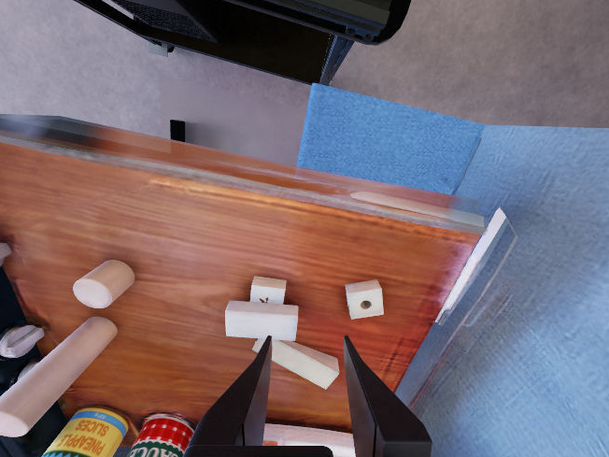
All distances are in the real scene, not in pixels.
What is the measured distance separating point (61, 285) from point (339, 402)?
321 millimetres

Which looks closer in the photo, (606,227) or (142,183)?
(142,183)

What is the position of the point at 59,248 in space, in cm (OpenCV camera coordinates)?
(-21.2, 1.9, 21.5)

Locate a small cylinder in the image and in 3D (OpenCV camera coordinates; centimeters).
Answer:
(102, 281), at (-15.9, 4.4, 19.4)

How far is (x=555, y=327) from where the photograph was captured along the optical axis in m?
0.272

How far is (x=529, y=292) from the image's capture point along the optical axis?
0.997 feet

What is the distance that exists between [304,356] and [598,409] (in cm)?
29.1

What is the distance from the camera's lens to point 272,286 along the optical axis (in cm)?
21.5

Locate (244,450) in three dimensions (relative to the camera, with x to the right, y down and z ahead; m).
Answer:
(-0.024, 0.089, 0.093)

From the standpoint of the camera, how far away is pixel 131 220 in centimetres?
20.6

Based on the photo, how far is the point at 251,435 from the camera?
0.117 m

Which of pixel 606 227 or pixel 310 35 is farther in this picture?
pixel 310 35

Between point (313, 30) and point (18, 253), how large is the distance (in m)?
0.655

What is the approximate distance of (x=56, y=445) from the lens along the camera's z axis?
25.5cm

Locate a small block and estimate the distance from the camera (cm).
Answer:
(366, 298), 21.7 cm

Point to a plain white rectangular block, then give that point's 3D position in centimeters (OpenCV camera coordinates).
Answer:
(276,321), at (-2.4, 8.2, 20.8)

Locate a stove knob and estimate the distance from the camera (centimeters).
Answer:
(7, 345), 21.9 centimeters

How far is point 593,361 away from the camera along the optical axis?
239mm

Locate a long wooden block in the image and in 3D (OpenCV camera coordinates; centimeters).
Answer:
[319, 366], at (1.6, 14.6, 24.9)

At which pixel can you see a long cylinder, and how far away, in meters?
(97, 335), 0.228 meters

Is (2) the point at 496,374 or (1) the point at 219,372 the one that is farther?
(2) the point at 496,374

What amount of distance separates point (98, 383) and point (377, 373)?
1.066 feet

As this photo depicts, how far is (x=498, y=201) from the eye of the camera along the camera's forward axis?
1.224 feet
